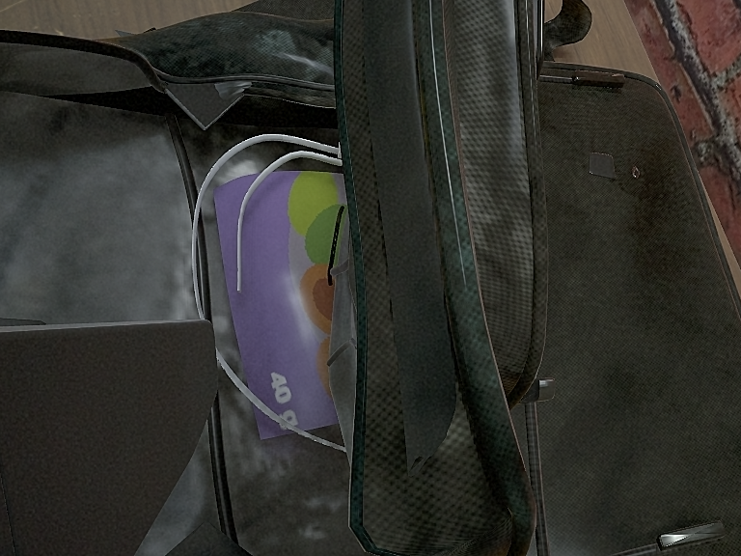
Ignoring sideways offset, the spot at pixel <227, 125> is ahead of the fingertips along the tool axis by 15 in.
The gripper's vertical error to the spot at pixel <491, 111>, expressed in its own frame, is 1 in up.
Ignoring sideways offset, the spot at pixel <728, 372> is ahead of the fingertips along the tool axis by 10 in.
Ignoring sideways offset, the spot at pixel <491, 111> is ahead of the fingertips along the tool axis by 3 in.
